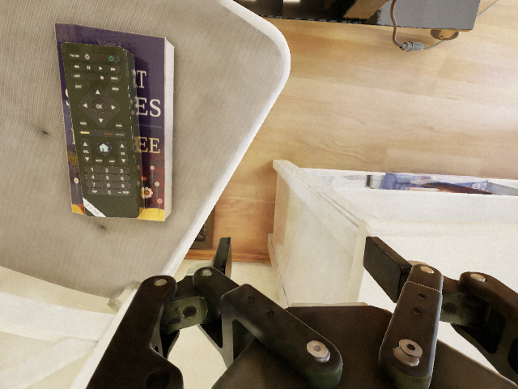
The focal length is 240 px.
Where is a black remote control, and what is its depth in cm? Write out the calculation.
Pixel: (111, 142)
Opposite edges: (96, 44), (121, 217)
Apparent size = √((121 − 96)² + (217 − 44)²) = 175 px
Physical size ≈ 16.0 cm
Distance = focal length × physical size ÷ apparent size = 240 × 16.0 ÷ 175 = 21.9 cm
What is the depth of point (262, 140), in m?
0.774
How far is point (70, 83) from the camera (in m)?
0.215
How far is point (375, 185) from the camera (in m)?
0.681
